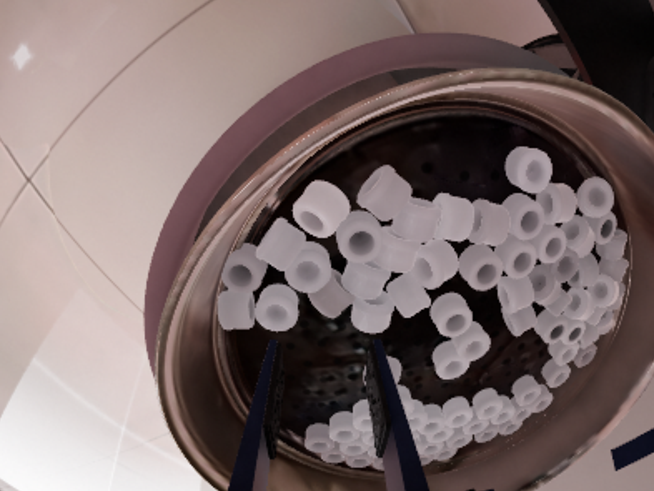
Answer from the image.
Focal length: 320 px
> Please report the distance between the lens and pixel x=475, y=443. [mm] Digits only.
251
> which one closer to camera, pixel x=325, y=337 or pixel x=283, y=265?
pixel x=283, y=265
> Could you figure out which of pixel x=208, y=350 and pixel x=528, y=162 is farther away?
pixel x=208, y=350
